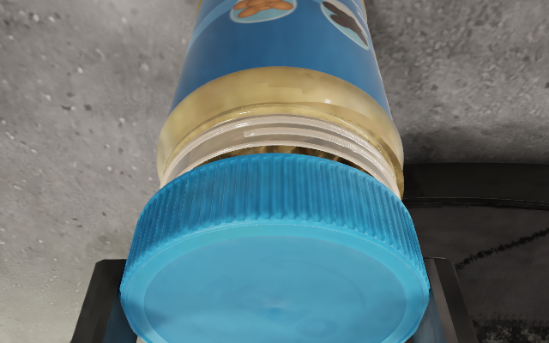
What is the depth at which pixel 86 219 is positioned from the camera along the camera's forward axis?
32.0 centimetres

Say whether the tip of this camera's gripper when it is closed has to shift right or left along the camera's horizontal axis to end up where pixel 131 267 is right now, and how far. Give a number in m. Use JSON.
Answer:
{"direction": "left", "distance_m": 0.030}

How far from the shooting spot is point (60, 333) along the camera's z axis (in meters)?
0.43

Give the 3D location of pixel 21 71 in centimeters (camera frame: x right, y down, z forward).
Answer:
(-12.6, -5.0, 23.9)

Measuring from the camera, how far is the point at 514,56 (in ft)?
0.75

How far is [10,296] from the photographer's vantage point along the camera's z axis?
1.277ft

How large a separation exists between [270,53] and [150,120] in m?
0.15

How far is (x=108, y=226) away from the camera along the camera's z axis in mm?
324

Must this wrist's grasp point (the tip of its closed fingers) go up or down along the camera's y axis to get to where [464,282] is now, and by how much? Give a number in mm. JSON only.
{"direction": "down", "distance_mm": 29}

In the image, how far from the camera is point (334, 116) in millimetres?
118

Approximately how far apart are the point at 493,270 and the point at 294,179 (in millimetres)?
166

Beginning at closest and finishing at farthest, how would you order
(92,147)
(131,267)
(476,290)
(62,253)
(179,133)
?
(131,267) → (179,133) → (476,290) → (92,147) → (62,253)

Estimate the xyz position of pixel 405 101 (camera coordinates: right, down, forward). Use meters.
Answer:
(0.068, -0.036, 0.249)

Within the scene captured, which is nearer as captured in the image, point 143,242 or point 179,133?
point 143,242

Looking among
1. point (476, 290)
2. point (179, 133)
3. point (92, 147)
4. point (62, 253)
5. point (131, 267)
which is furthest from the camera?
point (62, 253)

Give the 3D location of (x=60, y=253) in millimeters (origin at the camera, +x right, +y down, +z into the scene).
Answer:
(-156, 60, 347)

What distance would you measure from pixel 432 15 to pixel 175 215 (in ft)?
0.56

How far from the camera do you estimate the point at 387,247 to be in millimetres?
94

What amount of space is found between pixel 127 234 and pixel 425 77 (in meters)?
0.22

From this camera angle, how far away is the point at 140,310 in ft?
0.36

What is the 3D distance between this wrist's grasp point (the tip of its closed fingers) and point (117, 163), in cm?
18.4

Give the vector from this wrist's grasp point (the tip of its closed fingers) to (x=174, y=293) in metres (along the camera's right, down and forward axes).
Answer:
(-0.023, 0.006, -0.019)

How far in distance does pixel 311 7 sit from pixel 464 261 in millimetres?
143

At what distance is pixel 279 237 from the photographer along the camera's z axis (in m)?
0.09

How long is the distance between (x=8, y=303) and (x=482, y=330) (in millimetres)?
369

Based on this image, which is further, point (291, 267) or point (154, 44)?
point (154, 44)

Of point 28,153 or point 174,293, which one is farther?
point 28,153
